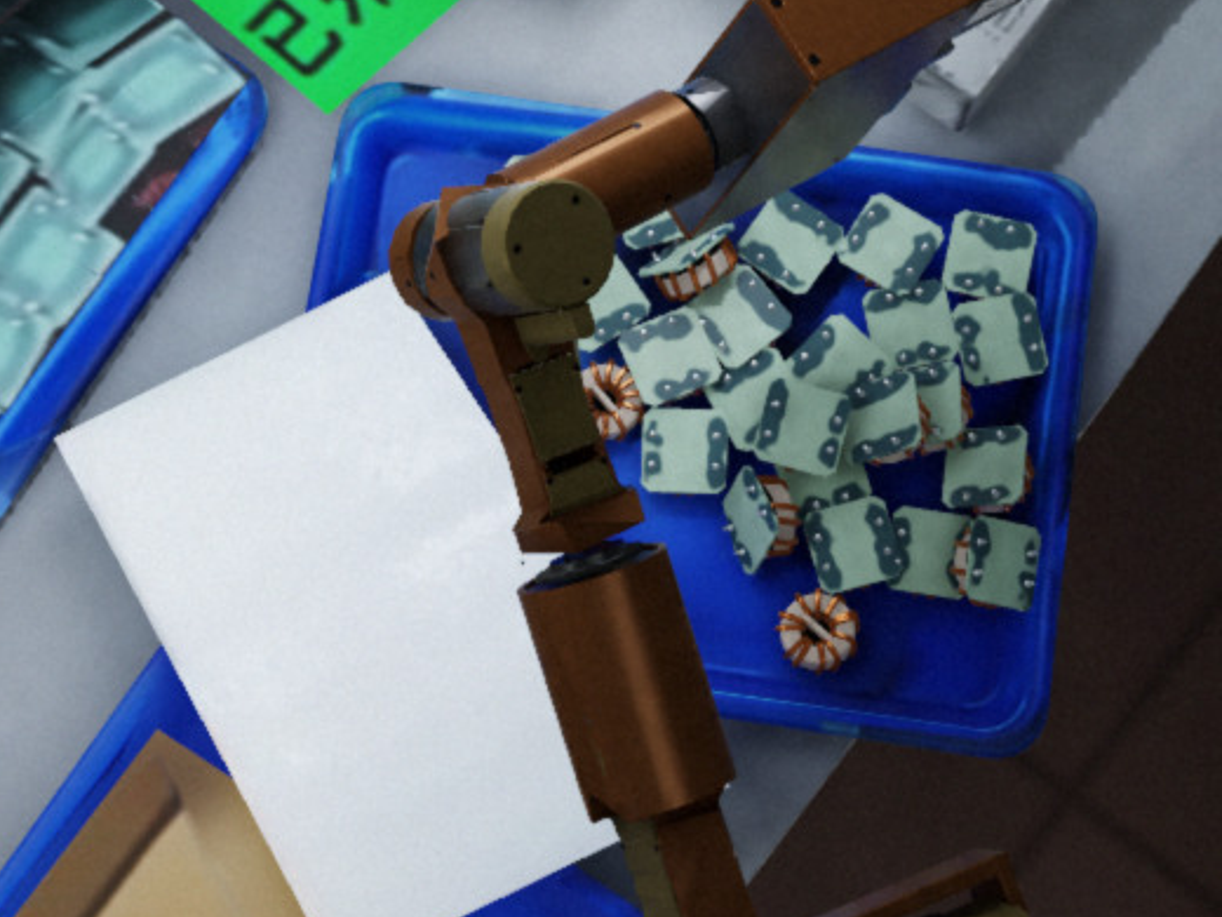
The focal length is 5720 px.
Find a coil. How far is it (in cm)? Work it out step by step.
Position in the image: (1004, 264)
Edges: (947, 249), (1031, 266)
Apparent size = √((1031 - 947)² + (266 - 249)²) = 86 px
True size ≈ 3.7 cm
Depth = focal length · true size / apparent size = 5720 · 3.7 / 86 = 246.1 cm
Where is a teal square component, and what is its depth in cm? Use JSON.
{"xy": [22, 154], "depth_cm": 243.3}
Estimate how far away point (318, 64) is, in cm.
247.8
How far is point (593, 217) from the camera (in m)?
2.109
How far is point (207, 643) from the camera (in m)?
2.378
